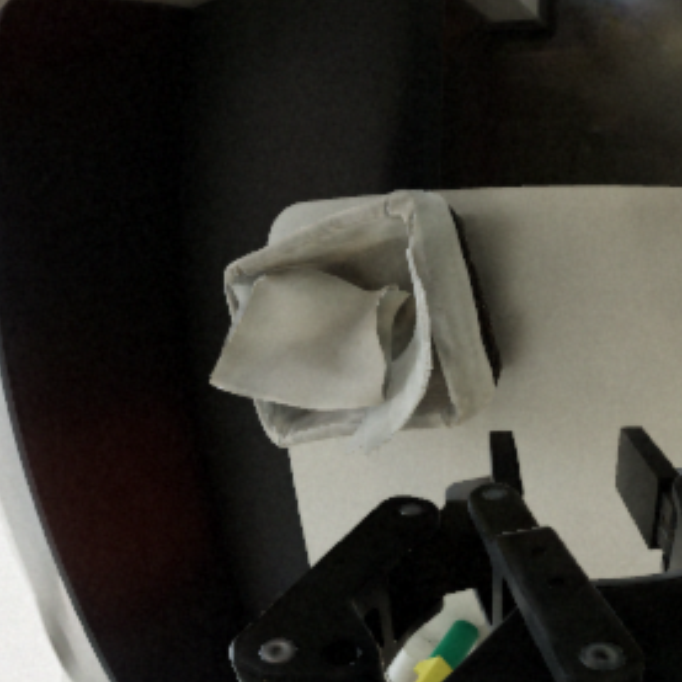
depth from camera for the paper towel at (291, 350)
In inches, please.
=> approximately 15.4 inches
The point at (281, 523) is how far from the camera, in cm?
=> approximately 98.2 centimetres
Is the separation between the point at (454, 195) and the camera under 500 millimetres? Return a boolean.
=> true
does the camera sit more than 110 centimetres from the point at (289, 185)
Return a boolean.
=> false
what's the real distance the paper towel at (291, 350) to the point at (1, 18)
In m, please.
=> approximately 0.782 metres
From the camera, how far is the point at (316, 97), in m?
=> approximately 0.750 metres
